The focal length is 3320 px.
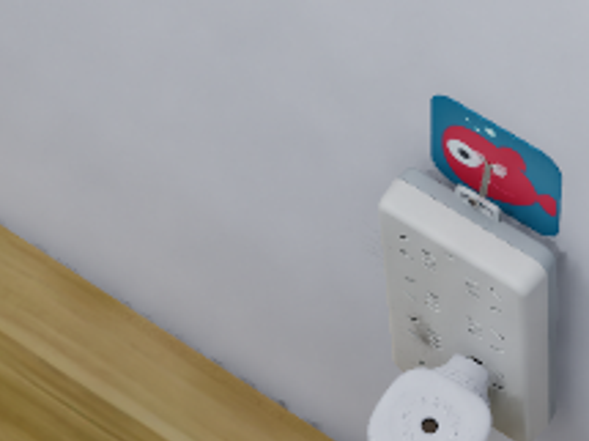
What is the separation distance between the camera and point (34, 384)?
195.0 centimetres

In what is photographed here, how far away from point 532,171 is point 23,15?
0.354 meters

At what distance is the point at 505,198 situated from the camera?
1.575 meters

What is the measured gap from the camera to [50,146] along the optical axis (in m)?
1.879

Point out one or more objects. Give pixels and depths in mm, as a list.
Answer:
- white mosquito repellent heater (453, 390): 1635 mm
- white power strip (442, 294): 1620 mm

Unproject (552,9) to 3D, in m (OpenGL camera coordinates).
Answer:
(0.110, 0.090, -1.418)

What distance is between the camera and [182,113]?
1.735 m

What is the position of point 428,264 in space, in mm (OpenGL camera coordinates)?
(65, -21, -1602)

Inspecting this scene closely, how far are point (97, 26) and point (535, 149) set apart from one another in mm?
299

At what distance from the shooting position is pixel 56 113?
1.839m

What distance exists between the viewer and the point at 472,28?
1474mm

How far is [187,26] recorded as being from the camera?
5.422 feet

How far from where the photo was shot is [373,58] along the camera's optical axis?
1555mm

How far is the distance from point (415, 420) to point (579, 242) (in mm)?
133
